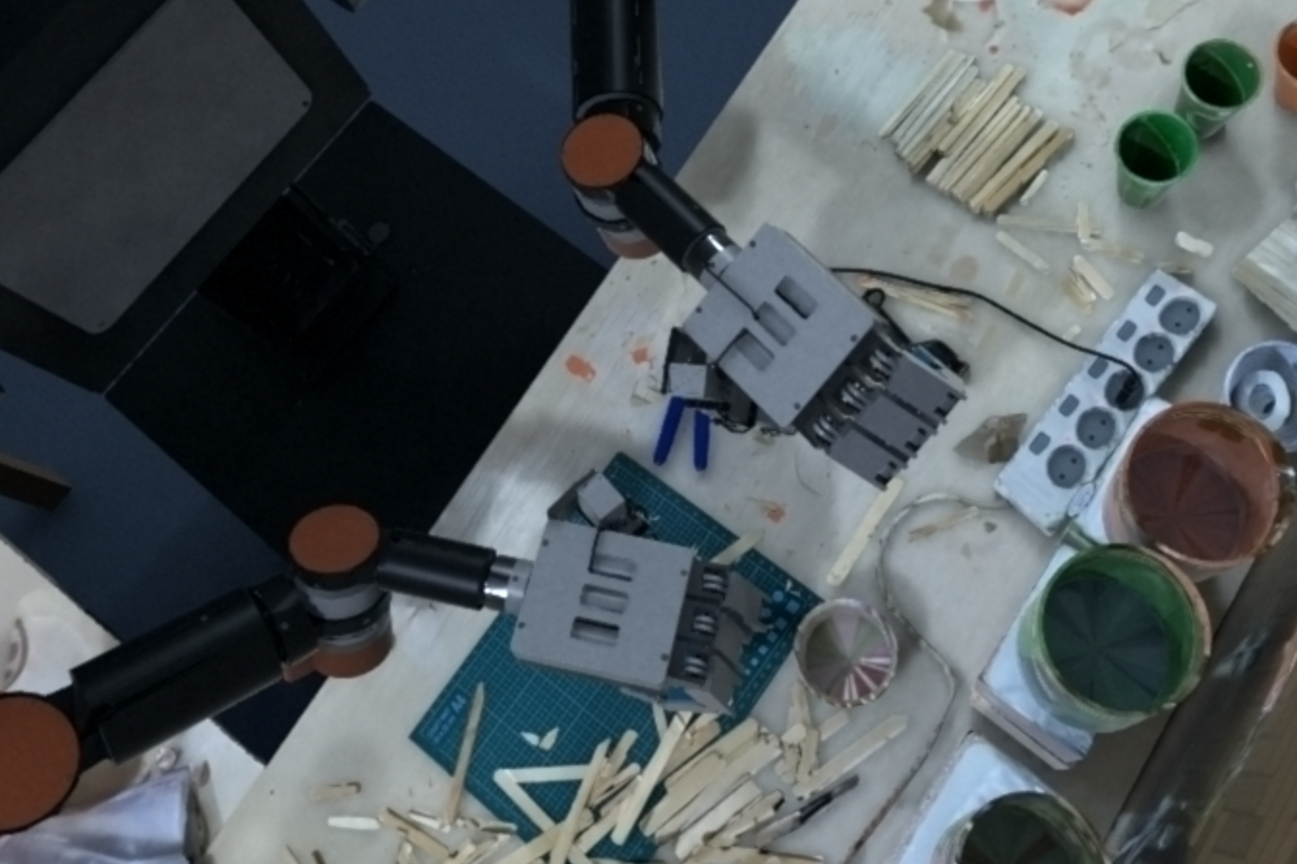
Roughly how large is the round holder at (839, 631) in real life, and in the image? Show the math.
Physical size ~ 8.4 cm
Opposite edges: (807, 614), (884, 691)
Size in pixels = sqrt((884 - 807)**2 + (691 - 614)**2) = 109 px
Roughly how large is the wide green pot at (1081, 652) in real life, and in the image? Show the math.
Physical size ~ 10.8 cm
Opposite edges: (1049, 577), (1174, 703)
Size in pixels = sqrt((1174 - 1049)**2 + (703 - 577)**2) = 177 px
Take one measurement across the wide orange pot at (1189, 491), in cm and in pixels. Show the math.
Physical size ~ 10.6 cm
Opposite edges: (1125, 451), (1285, 529)
Size in pixels = sqrt((1285 - 1125)**2 + (529 - 451)**2) = 178 px
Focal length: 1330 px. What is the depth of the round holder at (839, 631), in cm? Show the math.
Distance from the camera = focal length * physical size / size in pixels = 1330 * 8.4 / 109 = 102.5 cm
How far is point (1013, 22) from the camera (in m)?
1.301
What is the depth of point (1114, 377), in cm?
115.1
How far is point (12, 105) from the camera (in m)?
0.767
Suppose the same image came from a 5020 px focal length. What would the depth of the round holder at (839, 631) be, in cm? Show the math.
Distance from the camera = focal length * physical size / size in pixels = 5020 * 8.4 / 109 = 386.9 cm
